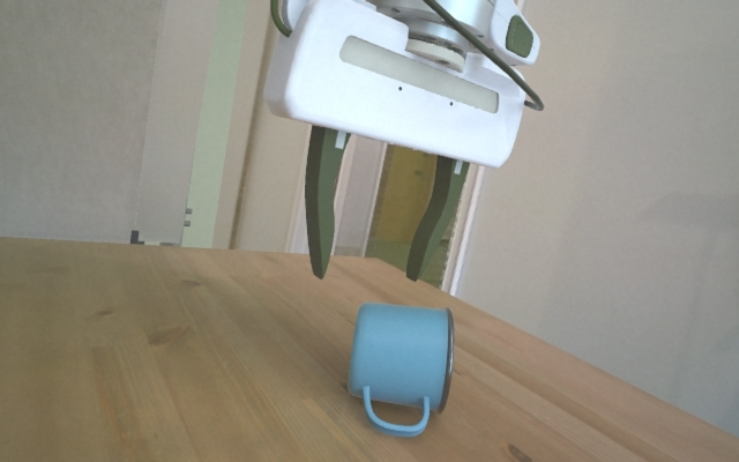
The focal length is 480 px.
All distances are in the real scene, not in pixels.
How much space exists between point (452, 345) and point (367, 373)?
0.228 ft

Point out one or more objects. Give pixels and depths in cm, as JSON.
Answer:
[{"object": "blue mug", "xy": [412, 349], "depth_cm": 38.0}]

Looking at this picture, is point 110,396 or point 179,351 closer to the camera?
point 110,396

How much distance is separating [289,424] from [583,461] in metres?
0.235

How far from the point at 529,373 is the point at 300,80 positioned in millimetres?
428

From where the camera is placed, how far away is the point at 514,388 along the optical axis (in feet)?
1.635

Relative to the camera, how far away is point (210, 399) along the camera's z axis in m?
0.371

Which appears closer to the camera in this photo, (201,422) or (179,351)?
(201,422)

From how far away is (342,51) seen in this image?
0.939 ft

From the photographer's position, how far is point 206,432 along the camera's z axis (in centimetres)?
32.9

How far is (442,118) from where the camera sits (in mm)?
340

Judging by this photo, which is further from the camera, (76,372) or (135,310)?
(135,310)

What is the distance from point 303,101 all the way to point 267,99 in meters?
0.027

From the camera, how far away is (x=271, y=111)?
29.6cm

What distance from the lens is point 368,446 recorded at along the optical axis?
0.350m

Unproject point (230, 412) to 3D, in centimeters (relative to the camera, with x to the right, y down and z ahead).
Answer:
(-10.3, 13.4, 35.8)

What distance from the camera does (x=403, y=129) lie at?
0.323m

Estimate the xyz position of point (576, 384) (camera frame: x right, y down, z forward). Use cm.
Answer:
(23.2, 17.1, 54.3)
